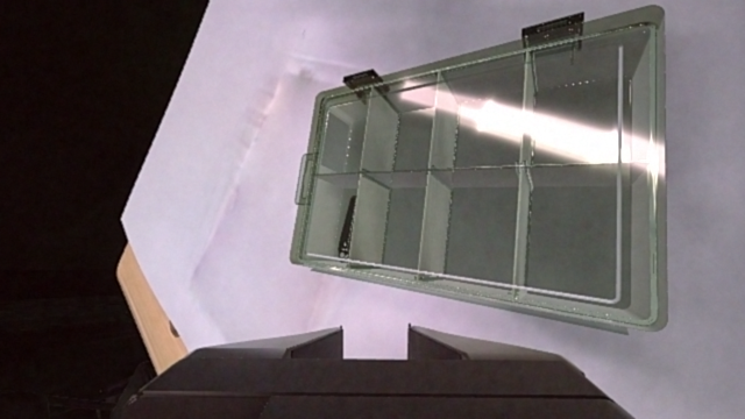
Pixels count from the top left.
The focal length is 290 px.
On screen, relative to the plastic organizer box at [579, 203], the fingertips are lower.
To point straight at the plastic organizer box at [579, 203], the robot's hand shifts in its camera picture up.
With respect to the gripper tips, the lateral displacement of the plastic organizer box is 0.088 m to the right.
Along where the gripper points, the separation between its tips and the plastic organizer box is 0.005 m.
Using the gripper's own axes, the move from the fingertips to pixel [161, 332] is 0.303 m to the left, 0.128 m down and 0.292 m forward.
